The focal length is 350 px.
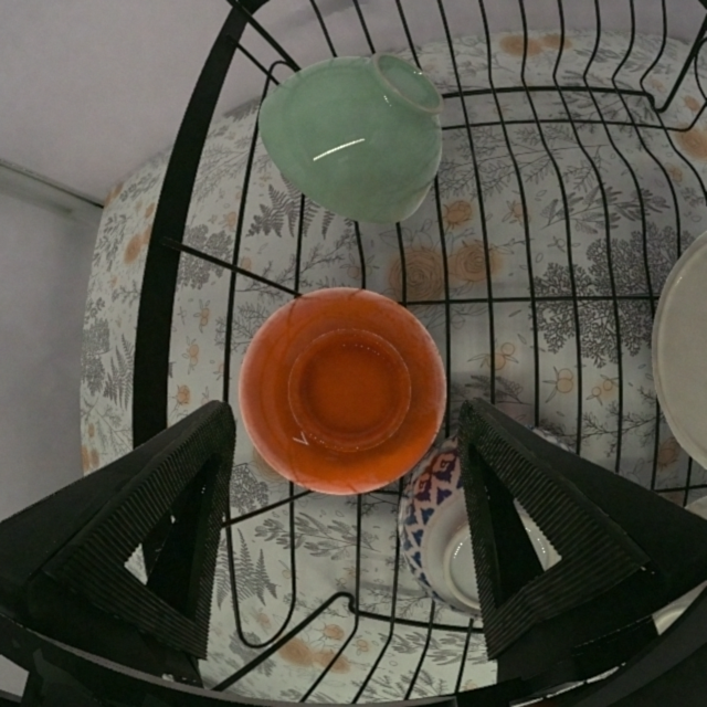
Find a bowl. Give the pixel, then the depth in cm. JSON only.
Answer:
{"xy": [338, 362], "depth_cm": 14.2}

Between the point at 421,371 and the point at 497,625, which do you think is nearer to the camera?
the point at 497,625

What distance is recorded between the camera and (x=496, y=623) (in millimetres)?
63

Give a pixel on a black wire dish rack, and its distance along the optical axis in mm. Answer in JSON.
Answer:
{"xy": [147, 362], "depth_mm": 111}

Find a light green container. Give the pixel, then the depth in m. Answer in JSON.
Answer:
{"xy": [377, 167], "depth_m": 0.154}

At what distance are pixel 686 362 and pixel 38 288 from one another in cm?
66.9

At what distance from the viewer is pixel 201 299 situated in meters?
0.311

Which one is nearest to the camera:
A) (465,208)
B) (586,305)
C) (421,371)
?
(421,371)

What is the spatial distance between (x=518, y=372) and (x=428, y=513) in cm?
10.6

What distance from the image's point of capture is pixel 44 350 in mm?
368

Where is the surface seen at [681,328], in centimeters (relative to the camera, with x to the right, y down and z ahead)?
(15.6, -1.2, 11.6)

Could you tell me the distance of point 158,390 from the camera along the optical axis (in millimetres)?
115

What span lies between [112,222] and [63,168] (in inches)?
4.99

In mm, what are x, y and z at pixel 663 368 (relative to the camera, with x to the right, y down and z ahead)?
(153, 7, 126)

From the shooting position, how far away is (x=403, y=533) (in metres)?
0.164

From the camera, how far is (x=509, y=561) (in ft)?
0.239

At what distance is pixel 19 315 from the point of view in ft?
1.083

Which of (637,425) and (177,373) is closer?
(637,425)

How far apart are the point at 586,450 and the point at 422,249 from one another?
0.173 meters

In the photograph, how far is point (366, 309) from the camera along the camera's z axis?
15.5cm
